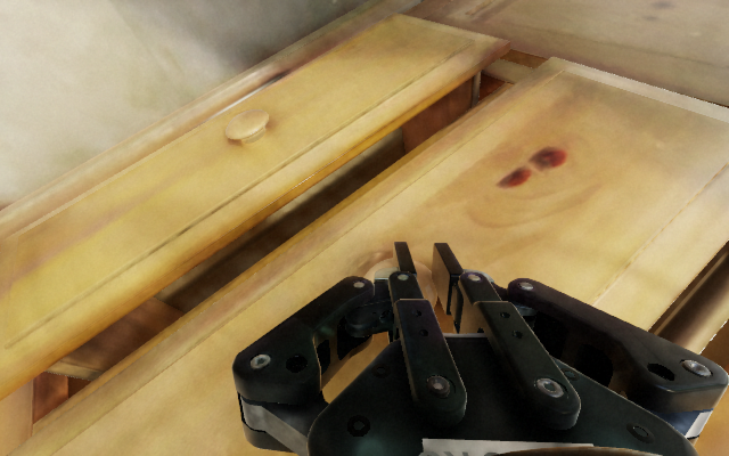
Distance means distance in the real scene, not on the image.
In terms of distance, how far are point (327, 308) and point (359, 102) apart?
24.9 centimetres

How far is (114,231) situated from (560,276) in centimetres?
34.6

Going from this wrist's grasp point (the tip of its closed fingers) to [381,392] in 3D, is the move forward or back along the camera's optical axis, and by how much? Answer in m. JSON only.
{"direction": "back", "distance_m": 0.095}

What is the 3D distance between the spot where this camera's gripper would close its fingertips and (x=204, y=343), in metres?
0.146

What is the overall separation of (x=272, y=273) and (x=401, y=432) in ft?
0.563

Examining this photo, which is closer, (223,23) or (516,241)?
(516,241)

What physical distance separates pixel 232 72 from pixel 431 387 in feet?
1.822

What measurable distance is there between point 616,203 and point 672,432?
16.4cm

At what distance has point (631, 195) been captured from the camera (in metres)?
0.191

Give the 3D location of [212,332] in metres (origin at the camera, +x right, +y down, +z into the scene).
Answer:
(-0.100, 0.069, 0.202)

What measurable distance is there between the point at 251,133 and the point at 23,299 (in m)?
0.226

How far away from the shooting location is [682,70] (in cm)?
28.8

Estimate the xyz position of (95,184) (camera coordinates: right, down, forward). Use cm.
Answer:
(-35.2, -5.7, 40.1)

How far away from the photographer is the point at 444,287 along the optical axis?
0.142 metres

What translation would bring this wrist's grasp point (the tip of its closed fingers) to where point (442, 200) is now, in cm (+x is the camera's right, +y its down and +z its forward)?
(2.5, -3.7, 4.9)

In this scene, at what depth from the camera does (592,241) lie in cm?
18.0

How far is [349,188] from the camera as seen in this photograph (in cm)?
54.6

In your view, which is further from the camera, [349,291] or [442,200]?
[442,200]

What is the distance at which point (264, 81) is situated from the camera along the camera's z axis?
453 mm

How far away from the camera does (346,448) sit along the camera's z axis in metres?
0.063

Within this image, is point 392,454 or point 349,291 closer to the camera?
point 392,454

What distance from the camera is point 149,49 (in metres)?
0.415

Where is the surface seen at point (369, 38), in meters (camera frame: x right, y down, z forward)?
(0.006, -0.235, 0.381)

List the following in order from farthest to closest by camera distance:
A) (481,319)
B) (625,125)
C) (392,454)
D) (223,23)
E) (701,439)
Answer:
(223,23)
(625,125)
(701,439)
(481,319)
(392,454)

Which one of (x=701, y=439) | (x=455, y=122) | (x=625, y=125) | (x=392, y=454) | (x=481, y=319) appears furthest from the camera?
(x=455, y=122)

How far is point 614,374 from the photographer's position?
3.55 inches

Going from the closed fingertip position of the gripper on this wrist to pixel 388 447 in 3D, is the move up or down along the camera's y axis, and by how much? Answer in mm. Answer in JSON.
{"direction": "down", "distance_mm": 28}
